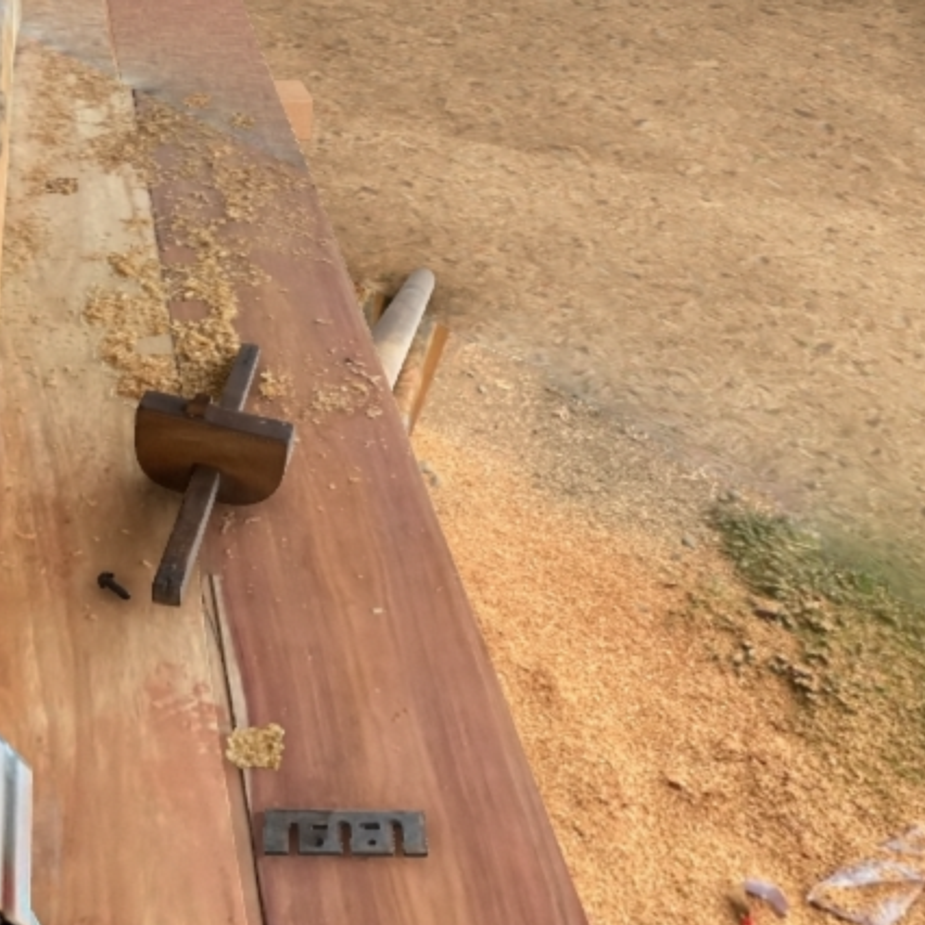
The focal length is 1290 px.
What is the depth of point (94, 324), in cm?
98.7
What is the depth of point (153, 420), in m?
0.81
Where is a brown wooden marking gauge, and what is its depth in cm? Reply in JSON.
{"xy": [229, 444], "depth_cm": 81.3}
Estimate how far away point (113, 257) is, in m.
1.07
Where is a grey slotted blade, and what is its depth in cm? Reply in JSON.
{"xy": [374, 843], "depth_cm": 64.9}
